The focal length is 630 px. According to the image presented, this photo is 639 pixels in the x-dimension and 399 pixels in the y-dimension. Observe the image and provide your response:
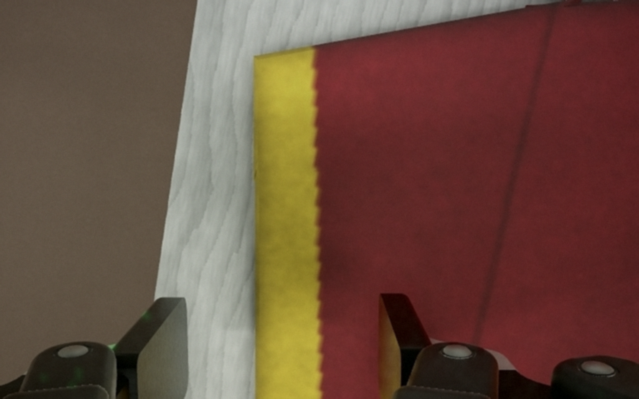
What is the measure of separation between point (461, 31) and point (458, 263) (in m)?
0.055

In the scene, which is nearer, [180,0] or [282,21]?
[282,21]

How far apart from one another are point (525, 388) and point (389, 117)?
73 mm

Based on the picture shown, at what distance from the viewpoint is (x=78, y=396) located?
6.9 cm

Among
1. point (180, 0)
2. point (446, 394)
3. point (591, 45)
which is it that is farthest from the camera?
point (180, 0)

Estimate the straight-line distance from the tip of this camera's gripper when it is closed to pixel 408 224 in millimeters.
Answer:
39

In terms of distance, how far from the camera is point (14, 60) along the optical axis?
25.5 cm

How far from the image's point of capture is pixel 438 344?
97 millimetres

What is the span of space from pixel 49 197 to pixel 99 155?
28mm

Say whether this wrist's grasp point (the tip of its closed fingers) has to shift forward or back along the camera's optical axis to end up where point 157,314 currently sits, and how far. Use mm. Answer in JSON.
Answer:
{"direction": "back", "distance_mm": 18}

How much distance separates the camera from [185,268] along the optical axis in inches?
6.17

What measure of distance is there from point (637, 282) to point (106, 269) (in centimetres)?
20.2

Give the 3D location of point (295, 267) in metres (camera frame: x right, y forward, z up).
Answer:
(-0.006, 0.152, -0.016)

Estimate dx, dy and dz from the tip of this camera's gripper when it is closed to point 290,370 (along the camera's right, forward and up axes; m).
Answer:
(0.001, 0.014, -0.012)

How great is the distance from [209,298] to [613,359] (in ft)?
0.317

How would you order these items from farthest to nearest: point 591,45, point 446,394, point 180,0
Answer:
point 180,0
point 591,45
point 446,394

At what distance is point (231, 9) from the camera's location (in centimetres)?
14.9

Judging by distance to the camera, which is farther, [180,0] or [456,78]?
[180,0]

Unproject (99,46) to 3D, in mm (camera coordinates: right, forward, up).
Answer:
(-89, 254, 62)

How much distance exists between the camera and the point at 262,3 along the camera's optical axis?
14.9 cm

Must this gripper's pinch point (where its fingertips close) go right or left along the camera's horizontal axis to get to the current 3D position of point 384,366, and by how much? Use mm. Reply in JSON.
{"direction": "right", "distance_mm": 21}

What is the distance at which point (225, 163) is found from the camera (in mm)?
154

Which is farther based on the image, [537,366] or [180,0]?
[180,0]

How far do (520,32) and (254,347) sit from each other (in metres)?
0.100

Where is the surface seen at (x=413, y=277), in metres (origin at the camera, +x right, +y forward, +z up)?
(0.023, 0.152, -0.019)

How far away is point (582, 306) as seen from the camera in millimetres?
153

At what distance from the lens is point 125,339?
0.109 metres
